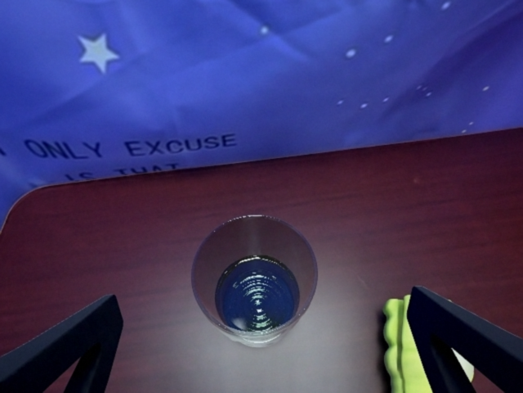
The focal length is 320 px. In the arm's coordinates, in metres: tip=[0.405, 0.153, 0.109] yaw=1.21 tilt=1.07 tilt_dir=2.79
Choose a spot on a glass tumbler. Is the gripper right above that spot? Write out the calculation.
Glass tumbler: pixel (252, 253)
Where the gripper would land: (268, 370)
Error right in the picture ≈ -0.010 m
Error up in the picture ≈ 0.080 m
Picture right, in the arm's axes = (cos(yaw), sin(yaw)) = (cos(1.21), sin(1.21)) = (0.353, 0.936)
Picture up, in the arm's axes = (-sin(yaw), cos(yaw)) = (-0.936, 0.353)
Move = error right × picture right + error up × picture up = -0.010 × (0.353, 0.936) + 0.080 × (-0.936, 0.353) = (-0.078, 0.019) m
Goal = tip + move = (0.405, 0.153) + (-0.078, 0.019) = (0.327, 0.172) m
Distance to move = √((-0.078)² + 0.019²) = 0.080 m
Lined up (within 0.02 m)? 0.080 ≥ 0.02, so no
